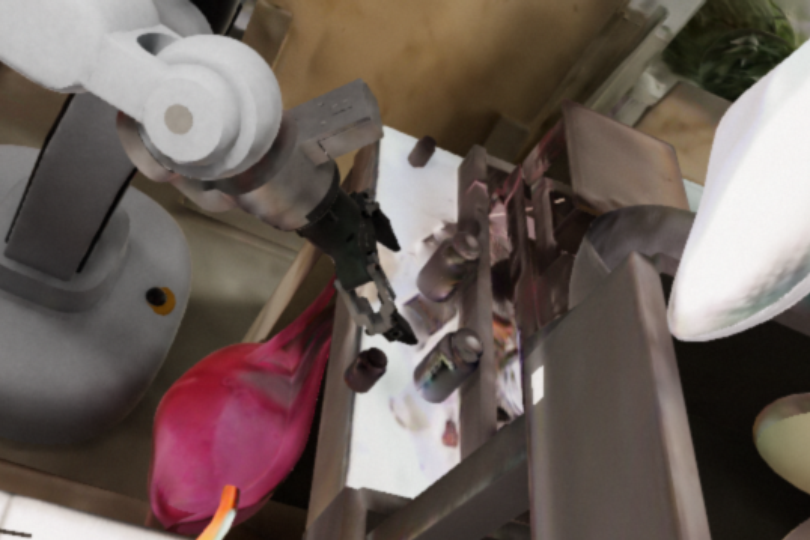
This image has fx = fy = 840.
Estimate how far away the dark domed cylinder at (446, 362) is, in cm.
84.0
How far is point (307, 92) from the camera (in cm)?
188.3
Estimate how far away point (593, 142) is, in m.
0.987
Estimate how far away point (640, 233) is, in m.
0.797
